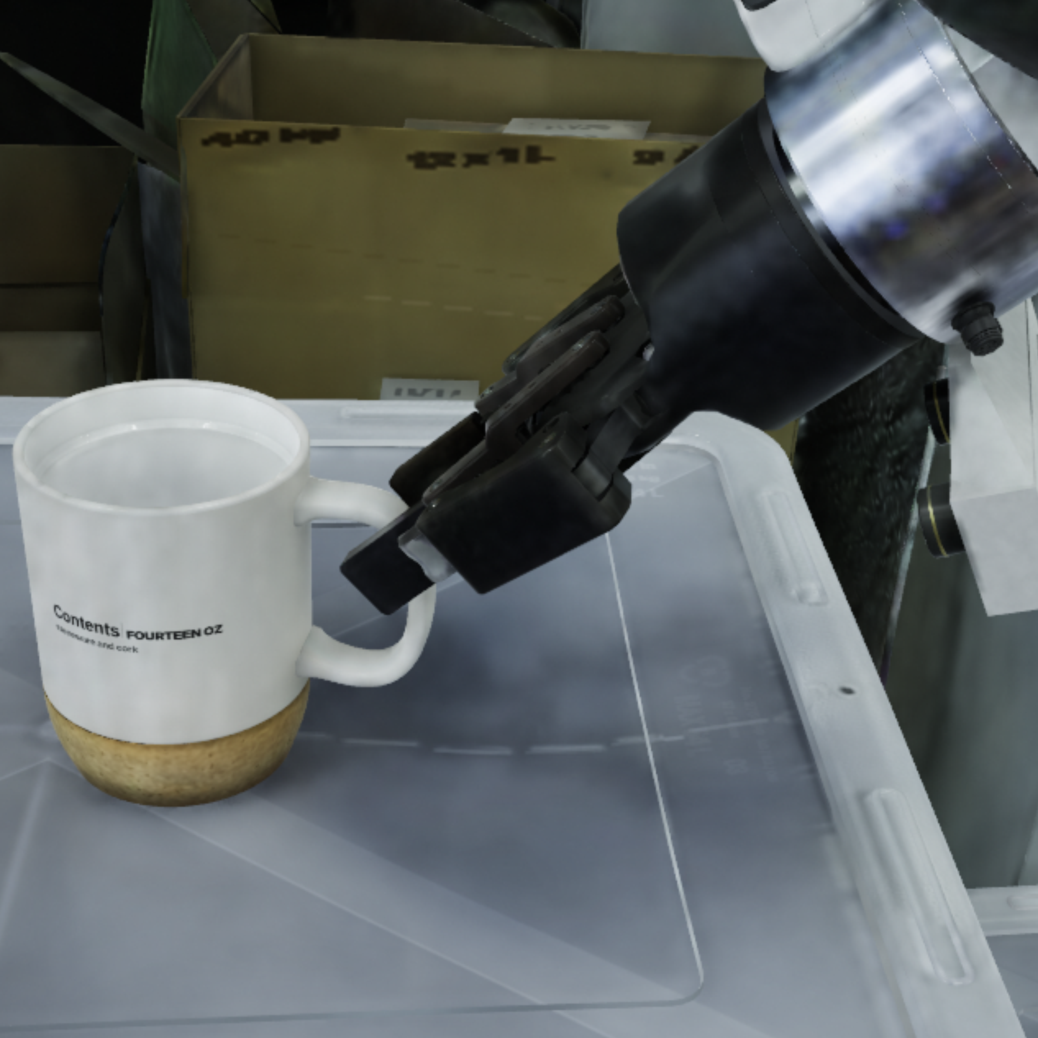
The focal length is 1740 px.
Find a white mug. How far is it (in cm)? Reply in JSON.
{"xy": [171, 702], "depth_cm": 53.1}
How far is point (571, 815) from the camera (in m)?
0.574
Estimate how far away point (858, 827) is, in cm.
55.4
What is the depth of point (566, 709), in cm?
62.5
